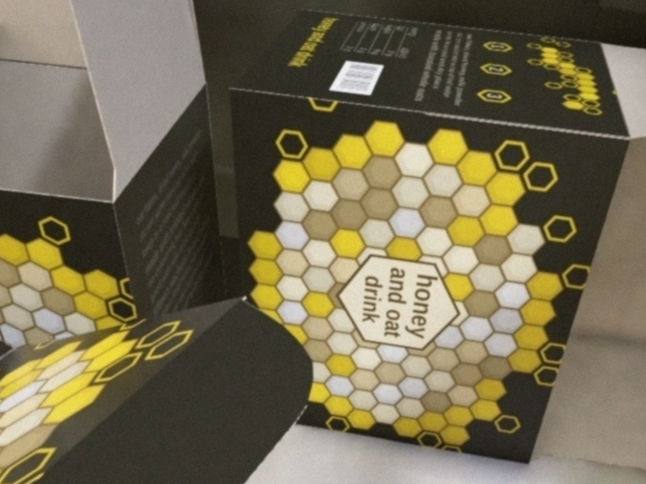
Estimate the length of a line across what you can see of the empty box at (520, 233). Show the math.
Physical size ≈ 15.3 cm
Edges: (495, 458), (542, 36)
Size in the image = √((542 − 495)² + (458 − 36)²) = 425 px
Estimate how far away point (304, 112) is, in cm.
19.9
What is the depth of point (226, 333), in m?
0.119
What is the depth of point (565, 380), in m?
0.307
